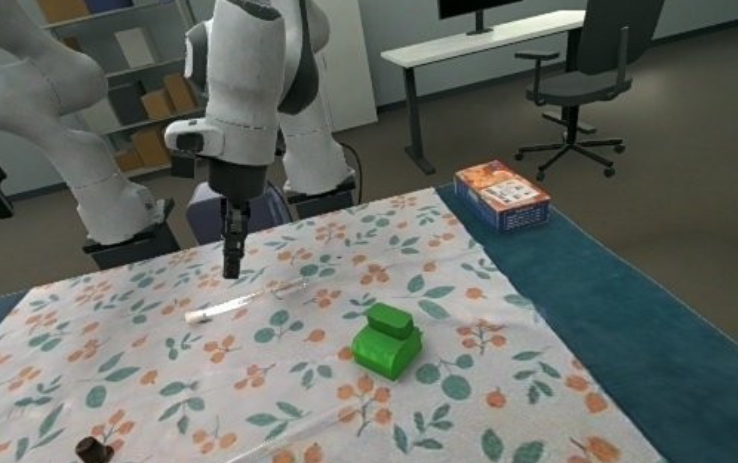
estimated depth of the green toy brick located at [386, 327]	19.0 in
the clear thin tube located at [282, 441] depth	16.3 in
pixel [325, 457] distance from viewpoint	15.8 in
pixel [331, 442]-pixel [417, 291] closer to camera	Pixel [331, 442]
camera range to the glass tube located at [276, 290]	25.9 in
depth at pixel [83, 169]	35.1 in
3D distance between the glass tube located at [276, 290] and the clear thin tube located at [282, 441]	11.0 in
